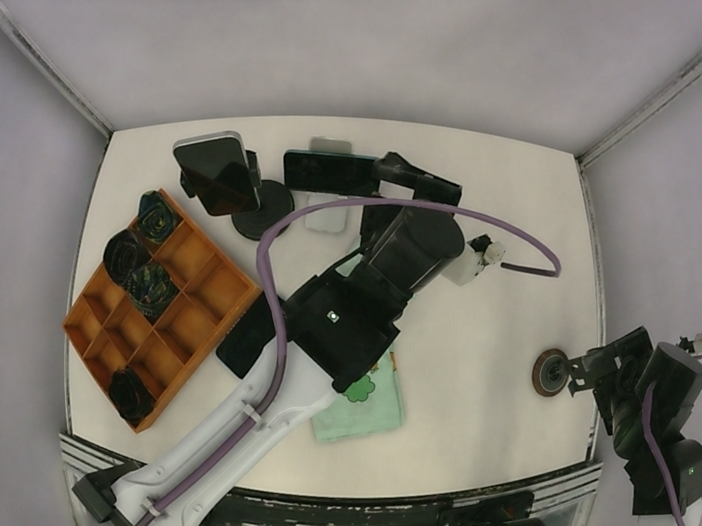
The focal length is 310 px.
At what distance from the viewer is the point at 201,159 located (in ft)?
0.908

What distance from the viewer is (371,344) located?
0.228 meters

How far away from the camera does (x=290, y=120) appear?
563 mm

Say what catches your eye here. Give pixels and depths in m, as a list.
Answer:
- black phone (219, 186): 0.326 m
- dark green patterned rolled tie (162, 292): 0.430 m
- black coiled strip (142, 401): 0.385 m

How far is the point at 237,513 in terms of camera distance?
0.406m

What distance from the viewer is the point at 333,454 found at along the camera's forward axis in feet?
1.456

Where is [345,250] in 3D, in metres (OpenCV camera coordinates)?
(-0.008, -0.021, 0.513)

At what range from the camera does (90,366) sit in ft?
1.335

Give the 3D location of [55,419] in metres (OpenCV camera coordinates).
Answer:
(-0.664, 0.352, 0.412)

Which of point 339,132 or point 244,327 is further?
point 339,132

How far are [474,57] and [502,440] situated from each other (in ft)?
2.188

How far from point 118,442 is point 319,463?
1.331ft

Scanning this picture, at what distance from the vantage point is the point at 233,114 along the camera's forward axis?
0.600m

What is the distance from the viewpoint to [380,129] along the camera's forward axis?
22.25 inches

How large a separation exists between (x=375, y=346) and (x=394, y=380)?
26.8cm

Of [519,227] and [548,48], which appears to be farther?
[519,227]

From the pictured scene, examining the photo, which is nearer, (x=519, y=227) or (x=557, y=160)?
(x=519, y=227)

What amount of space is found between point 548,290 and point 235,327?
56.6 centimetres
